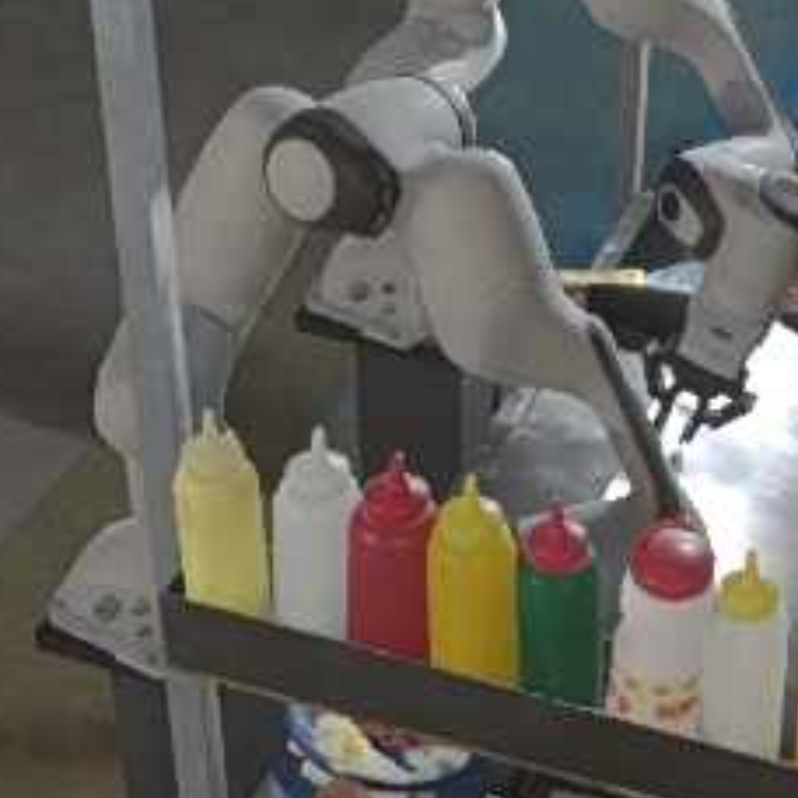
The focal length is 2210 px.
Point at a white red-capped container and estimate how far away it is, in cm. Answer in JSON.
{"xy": [673, 684], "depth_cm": 159.3}
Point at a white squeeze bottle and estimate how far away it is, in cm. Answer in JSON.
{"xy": [733, 649], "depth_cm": 155.8}
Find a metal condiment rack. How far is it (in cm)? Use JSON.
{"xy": [600, 764], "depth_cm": 165.7}
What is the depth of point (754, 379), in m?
2.52
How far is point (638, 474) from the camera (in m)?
1.87
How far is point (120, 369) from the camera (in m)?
1.98
